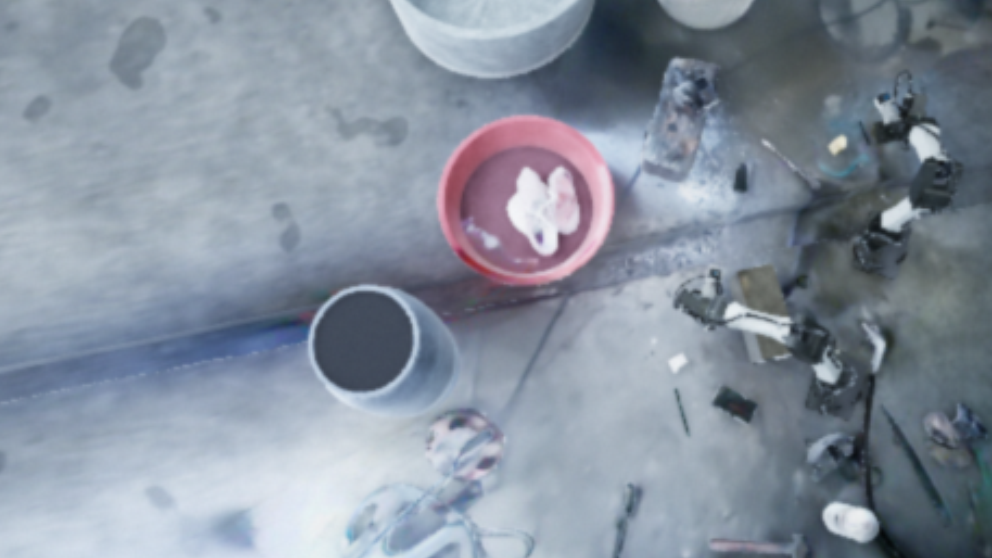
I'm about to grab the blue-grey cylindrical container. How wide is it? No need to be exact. The true width of the blue-grey cylindrical container is 0.3 m.
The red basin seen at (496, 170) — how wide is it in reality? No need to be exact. The red basin seen at (496, 170) has a width of 0.5 m.
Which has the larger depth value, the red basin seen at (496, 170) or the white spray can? Seen from the camera, of the red basin seen at (496, 170) and the white spray can the further one is the red basin.
